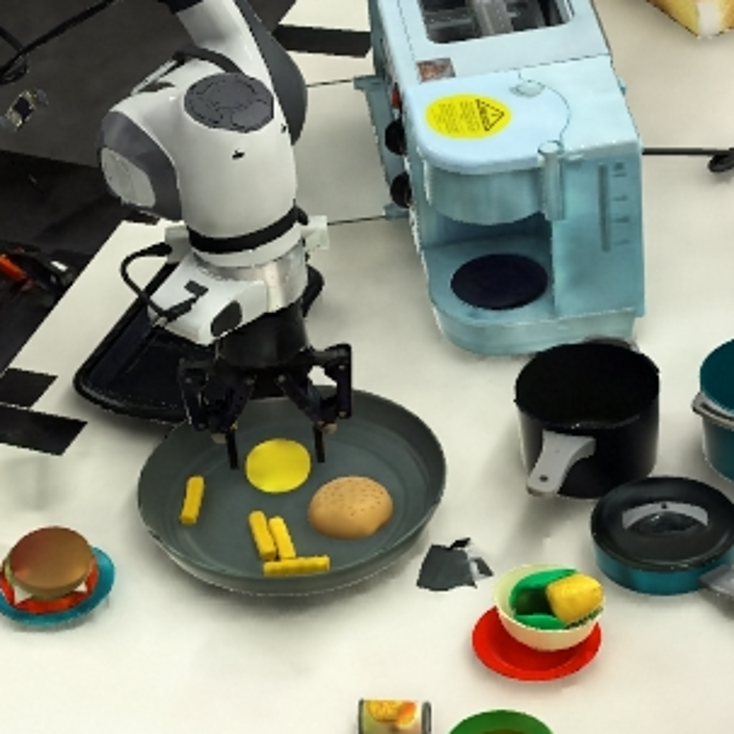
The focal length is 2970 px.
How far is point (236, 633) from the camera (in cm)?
232.6
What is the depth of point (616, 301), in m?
2.508
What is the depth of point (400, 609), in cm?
231.7
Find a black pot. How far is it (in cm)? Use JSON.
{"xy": [599, 449], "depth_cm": 234.0}
